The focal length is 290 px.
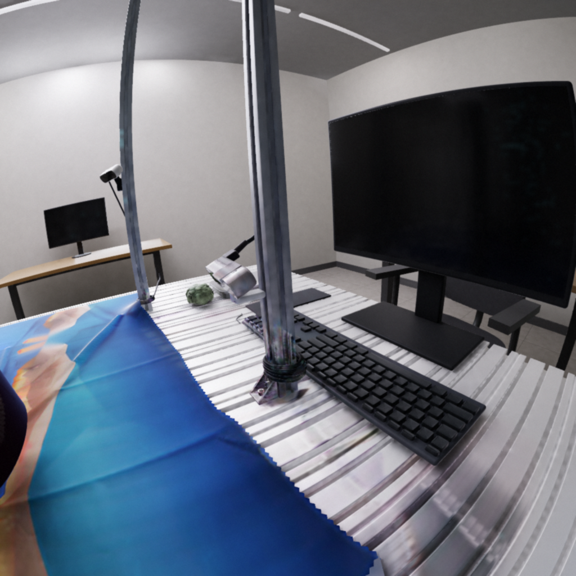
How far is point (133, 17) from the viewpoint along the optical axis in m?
0.422

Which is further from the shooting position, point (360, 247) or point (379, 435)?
point (360, 247)

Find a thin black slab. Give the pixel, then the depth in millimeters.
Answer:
(305, 297), 714 millimeters

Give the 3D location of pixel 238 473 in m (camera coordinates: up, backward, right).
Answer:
(-0.185, -0.244, -0.050)

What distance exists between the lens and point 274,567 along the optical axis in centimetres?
14.7

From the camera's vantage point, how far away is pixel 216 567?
0.144 m

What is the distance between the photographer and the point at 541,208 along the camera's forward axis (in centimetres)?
28.4

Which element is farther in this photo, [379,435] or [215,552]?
[379,435]

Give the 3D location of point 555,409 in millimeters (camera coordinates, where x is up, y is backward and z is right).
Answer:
(-171, -254, 377)

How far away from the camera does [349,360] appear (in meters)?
0.402

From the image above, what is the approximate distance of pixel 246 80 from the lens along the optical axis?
0.262 m

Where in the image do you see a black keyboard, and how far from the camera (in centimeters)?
(390, 396), 31.5 centimeters

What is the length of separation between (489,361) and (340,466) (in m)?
0.310

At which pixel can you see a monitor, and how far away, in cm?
[446, 183], 41.3 cm

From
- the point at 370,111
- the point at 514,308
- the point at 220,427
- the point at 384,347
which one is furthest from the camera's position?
the point at 514,308

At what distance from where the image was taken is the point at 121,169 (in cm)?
53.7

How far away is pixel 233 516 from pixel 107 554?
0.411 ft

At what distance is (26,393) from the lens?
0.329m

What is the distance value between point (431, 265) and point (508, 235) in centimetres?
15.9

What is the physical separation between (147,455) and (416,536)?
0.925 ft
